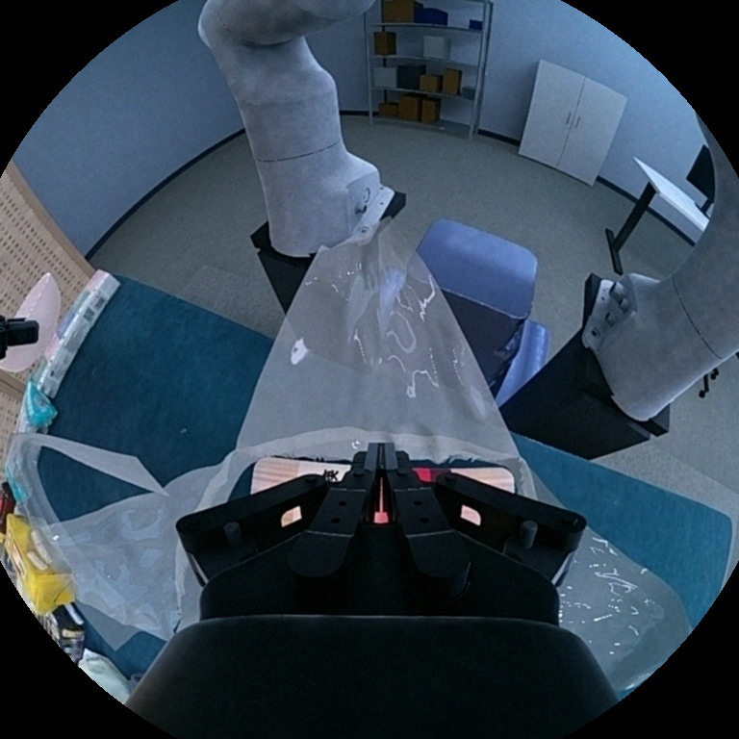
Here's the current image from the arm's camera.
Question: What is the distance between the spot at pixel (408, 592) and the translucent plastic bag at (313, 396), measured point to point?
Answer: 15.8 cm

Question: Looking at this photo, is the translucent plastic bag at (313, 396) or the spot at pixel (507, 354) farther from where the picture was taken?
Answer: The spot at pixel (507, 354)

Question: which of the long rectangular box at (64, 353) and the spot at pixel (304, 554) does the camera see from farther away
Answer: The long rectangular box at (64, 353)

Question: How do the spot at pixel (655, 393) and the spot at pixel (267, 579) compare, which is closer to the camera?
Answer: The spot at pixel (267, 579)

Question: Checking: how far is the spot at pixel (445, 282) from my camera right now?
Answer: 33.4 cm

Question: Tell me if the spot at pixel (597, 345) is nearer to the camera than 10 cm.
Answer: No

